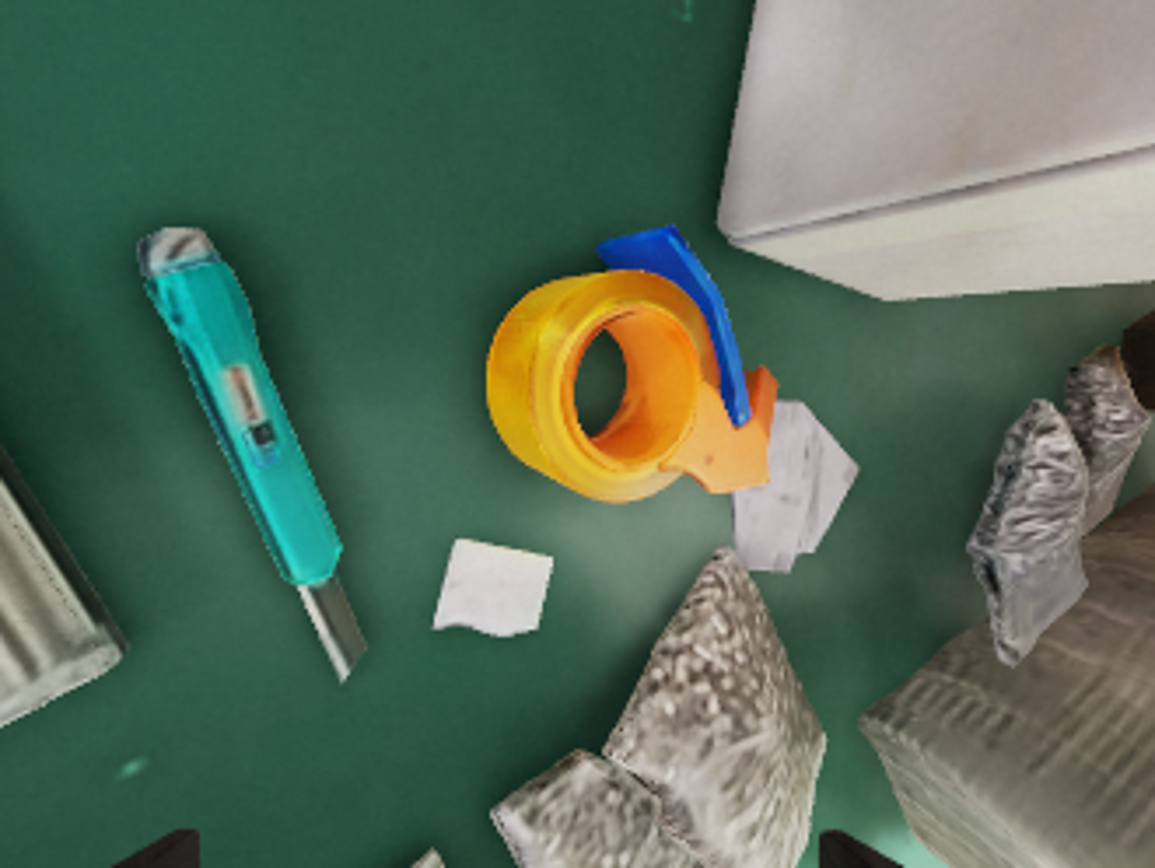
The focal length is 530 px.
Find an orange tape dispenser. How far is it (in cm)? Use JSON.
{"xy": [687, 351], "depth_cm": 25.0}
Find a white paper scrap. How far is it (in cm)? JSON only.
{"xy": [470, 593], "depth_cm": 27.1}
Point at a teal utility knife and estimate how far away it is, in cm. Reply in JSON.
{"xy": [246, 421], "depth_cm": 20.6}
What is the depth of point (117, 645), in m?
0.198
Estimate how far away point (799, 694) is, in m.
0.363
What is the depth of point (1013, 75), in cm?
18.8
